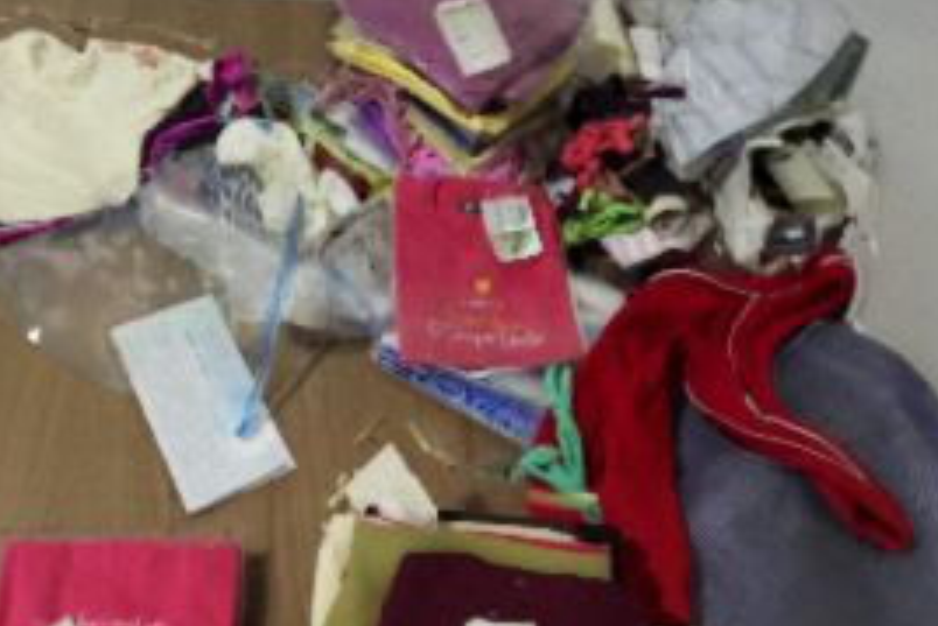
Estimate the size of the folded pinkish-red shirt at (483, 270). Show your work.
Real size ≈ 18.9 cm
Endpoints: (395, 276), (566, 266)
Size in pixels = √((566 − 395)² + (276 − 266)²) = 171 px
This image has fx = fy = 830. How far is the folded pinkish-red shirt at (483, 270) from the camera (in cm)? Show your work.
Depth = focal length × real size / size in pixels = 830 × 18.9 / 171 = 91.7 cm
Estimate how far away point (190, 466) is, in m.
0.76
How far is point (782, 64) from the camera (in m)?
0.95
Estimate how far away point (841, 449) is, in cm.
75.0
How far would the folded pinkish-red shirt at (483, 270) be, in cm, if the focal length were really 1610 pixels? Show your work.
Depth = focal length × real size / size in pixels = 1610 × 18.9 / 171 = 177.9 cm
